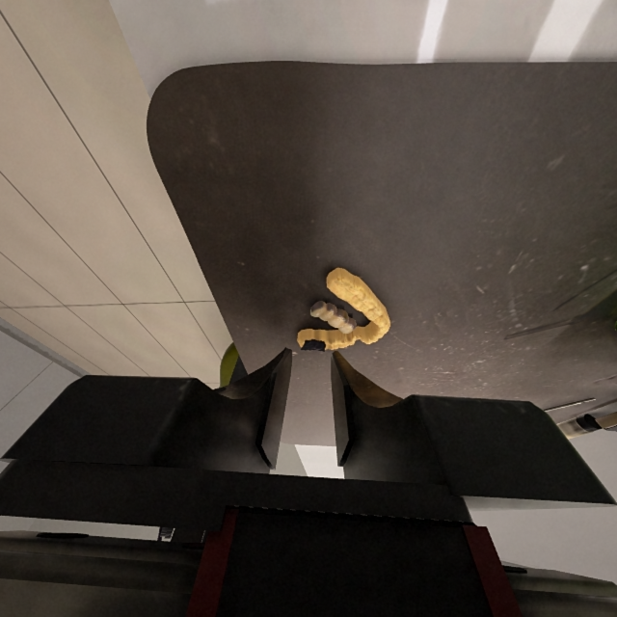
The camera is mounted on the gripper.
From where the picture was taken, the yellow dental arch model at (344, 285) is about 112 millimetres away.
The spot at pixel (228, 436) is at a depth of 49 millimetres.
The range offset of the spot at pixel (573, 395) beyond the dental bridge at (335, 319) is 76 millimetres.
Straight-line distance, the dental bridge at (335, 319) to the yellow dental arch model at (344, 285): 31 millimetres.
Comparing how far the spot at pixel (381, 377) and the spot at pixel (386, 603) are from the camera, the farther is the spot at pixel (381, 377).
